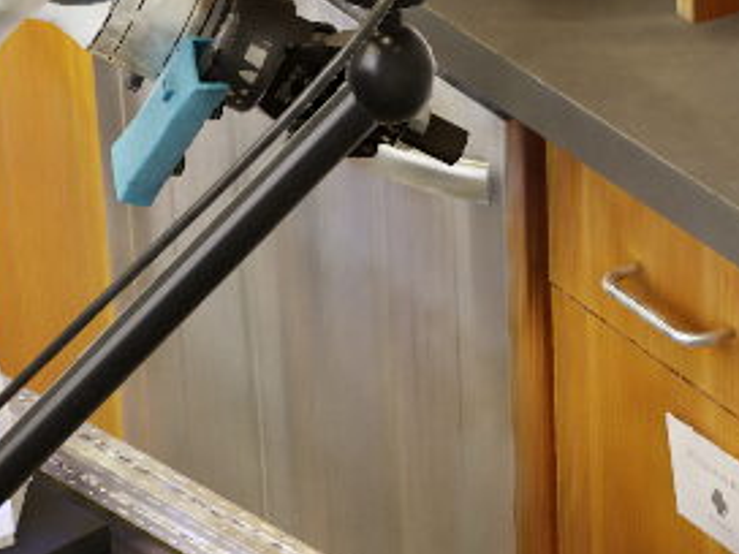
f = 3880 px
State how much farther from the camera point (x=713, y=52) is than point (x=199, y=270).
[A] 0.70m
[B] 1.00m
[B] 1.00m

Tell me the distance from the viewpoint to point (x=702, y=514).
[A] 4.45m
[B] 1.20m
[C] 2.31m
[C] 2.31m

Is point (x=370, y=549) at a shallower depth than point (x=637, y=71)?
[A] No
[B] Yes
[A] No

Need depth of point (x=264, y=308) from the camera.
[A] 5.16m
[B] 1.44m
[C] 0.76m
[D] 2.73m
[D] 2.73m

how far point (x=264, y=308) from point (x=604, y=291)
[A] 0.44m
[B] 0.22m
[A] 0.44m

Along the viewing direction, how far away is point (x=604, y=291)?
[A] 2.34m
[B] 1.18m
[A] 2.34m

